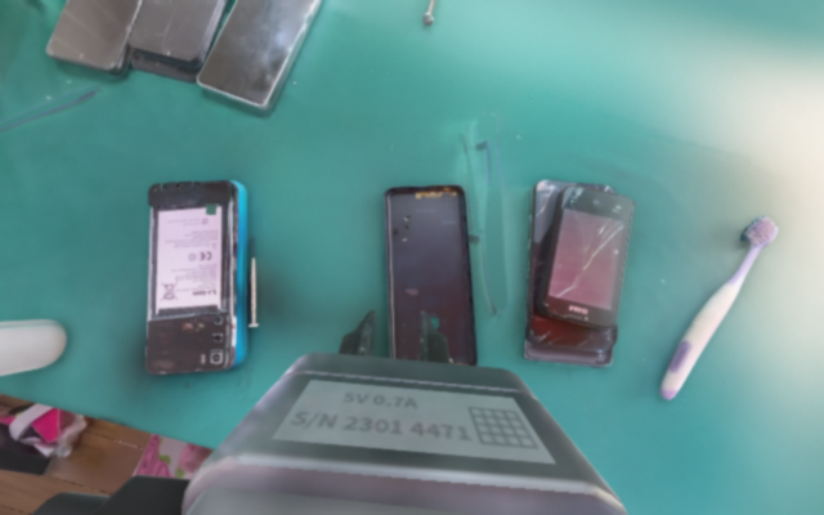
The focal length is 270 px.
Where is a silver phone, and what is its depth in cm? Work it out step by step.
Position in the image: (263, 56)
Opposite edges: (222, 26), (294, 59)
Span in the image = sqrt((294 - 222)^2 + (59 - 26)^2) = 79 px
Actual span ≈ 7.8 cm
Depth = focal length * actual span / span in the image = 270 * 7.8 / 79 = 26.7 cm
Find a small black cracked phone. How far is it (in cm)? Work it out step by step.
Position in the image: (583, 282)
Opposite edges: (575, 321), (599, 189)
Span in the image = sqrt((599 - 575)^2 + (321 - 189)^2) = 134 px
Actual span ≈ 11.6 cm
Depth = focal length * actual span / span in the image = 270 * 11.6 / 134 = 23.4 cm
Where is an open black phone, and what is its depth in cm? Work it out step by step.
Position in the image: (201, 258)
Opposite edges: (190, 371), (193, 204)
Span in the image = sqrt((193 - 190)^2 + (371 - 204)^2) = 167 px
Actual span ≈ 14.3 cm
Depth = focal length * actual span / span in the image = 270 * 14.3 / 167 = 23.1 cm
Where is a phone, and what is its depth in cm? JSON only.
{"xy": [89, 39], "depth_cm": 27.2}
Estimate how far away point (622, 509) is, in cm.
2.4
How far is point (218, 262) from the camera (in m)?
0.24
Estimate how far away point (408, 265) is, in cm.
25.6
